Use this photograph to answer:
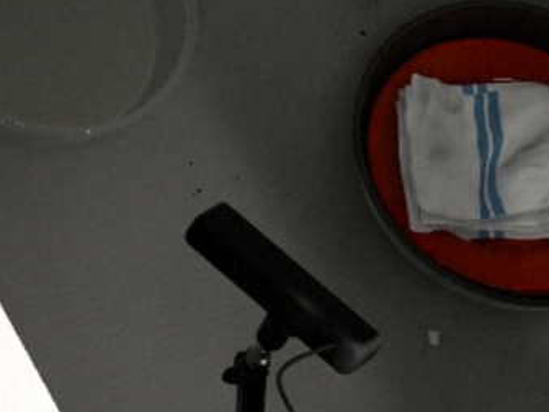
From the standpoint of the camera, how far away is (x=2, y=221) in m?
4.430

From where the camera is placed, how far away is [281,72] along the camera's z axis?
4.583 m

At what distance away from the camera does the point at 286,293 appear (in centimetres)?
393.3

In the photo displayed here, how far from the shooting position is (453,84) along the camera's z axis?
180.81 inches

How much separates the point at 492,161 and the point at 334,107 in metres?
0.155

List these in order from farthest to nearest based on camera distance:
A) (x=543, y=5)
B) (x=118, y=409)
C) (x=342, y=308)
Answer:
(x=543, y=5) > (x=118, y=409) > (x=342, y=308)

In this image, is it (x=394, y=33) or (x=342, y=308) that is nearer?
(x=342, y=308)

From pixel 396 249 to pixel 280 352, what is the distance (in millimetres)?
160

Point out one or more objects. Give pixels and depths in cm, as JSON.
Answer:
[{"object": "white blue striped towel", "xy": [523, 131], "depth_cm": 456.4}]

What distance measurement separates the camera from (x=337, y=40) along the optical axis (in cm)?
461.6

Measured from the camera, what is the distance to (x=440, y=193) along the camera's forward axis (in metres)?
4.500

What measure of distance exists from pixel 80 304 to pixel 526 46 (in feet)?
1.668

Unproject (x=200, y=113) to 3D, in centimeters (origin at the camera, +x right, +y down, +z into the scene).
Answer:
(-6.7, -8.3, 453.8)

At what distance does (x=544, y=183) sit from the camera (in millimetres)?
4529

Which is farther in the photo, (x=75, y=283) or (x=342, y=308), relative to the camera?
(x=75, y=283)

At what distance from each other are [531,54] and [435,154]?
16.0 cm

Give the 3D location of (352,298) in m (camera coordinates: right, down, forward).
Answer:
(0.069, 0.082, 4.493)

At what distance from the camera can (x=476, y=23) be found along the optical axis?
462.6 centimetres
